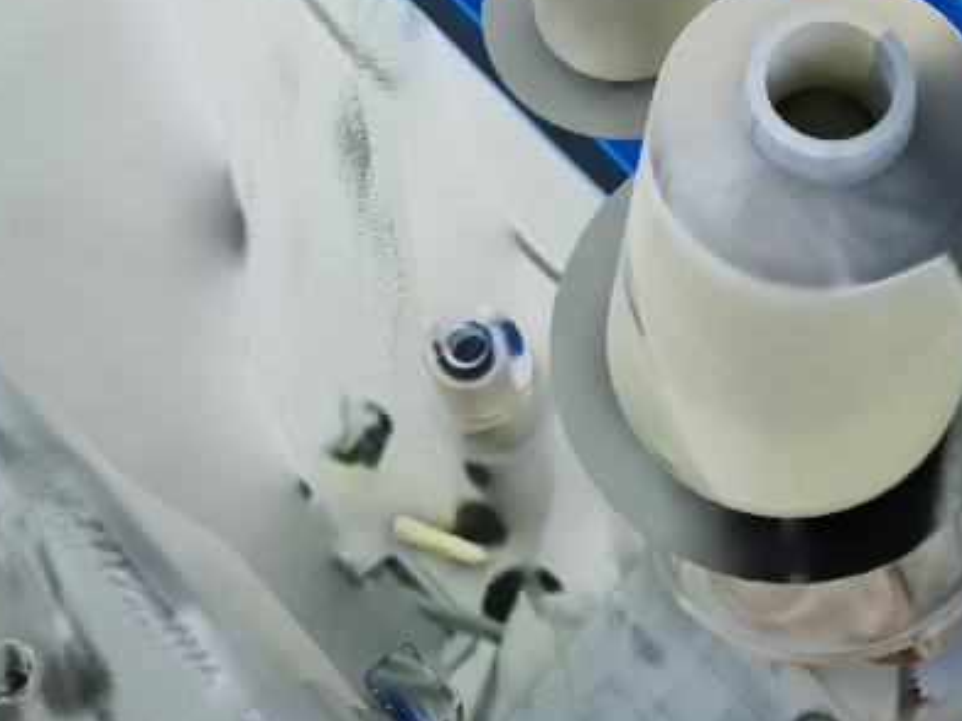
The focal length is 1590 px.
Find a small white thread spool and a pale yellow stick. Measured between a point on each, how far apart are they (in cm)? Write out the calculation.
Small white thread spool: pixel (504, 373), depth: about 79.2 cm
Pale yellow stick: pixel (442, 545), depth: about 84.1 cm
Difference in the image plane: about 10.5 cm
Depth difference = 84.1 - 79.2 = 4.9 cm
Total distance = sqrt(difference in the image plane^2 + depth difference^2) = sqrt(10.5^2 + 4.9^2) = 11.6 cm
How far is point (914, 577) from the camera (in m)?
0.81
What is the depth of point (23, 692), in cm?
58.6
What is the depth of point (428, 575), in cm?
84.5
